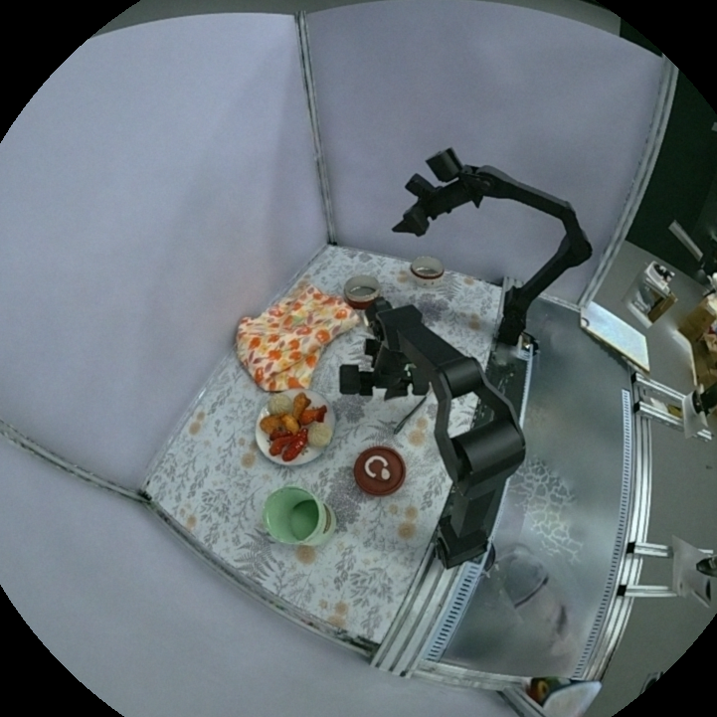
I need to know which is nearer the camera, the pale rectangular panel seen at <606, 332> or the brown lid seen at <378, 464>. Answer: the brown lid
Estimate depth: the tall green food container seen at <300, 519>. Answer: approximately 56.5 cm
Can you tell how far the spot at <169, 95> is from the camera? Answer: approximately 36.4 cm
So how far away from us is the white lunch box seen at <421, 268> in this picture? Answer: approximately 102.1 cm
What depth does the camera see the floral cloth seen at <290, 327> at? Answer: approximately 85.7 cm
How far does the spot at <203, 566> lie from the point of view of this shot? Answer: approximately 52.1 cm
